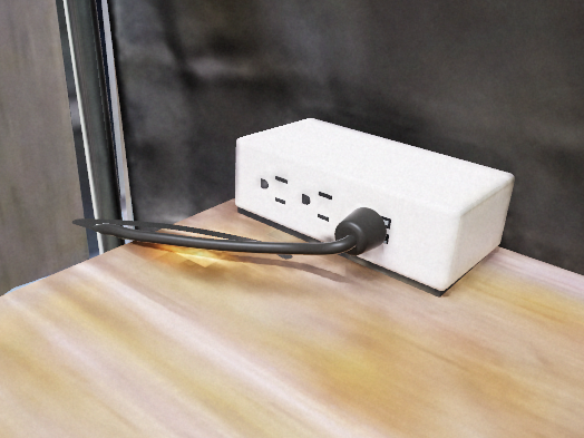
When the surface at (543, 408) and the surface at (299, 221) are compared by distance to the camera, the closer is the surface at (543, 408).
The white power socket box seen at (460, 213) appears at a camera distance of 0.271 m.
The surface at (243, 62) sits 0.422 m from the camera.
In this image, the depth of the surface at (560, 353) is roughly 0.256 m.
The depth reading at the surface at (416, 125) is 0.362 m.
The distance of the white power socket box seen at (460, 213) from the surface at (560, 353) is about 0.073 m.
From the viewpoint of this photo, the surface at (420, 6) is 0.323 m away.
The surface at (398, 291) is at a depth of 0.295 m.
